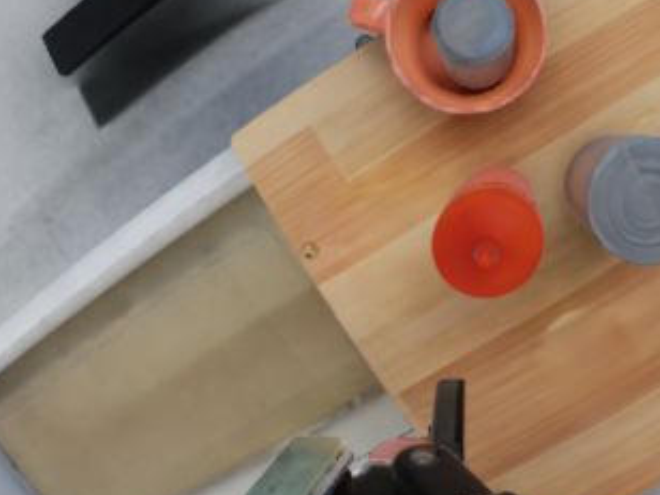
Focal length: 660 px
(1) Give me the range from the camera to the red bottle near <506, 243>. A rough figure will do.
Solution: Roughly 18 centimetres.
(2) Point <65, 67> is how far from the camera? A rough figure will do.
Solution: It's roughly 84 centimetres from the lens.
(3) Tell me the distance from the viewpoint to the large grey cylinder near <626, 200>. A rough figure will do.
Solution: About 20 centimetres.
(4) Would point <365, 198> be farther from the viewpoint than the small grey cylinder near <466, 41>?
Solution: Yes
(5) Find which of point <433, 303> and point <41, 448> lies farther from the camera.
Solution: That's point <41, 448>.
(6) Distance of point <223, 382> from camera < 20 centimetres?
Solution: No
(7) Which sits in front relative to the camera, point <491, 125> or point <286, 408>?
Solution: Point <491, 125> is the nearer one.
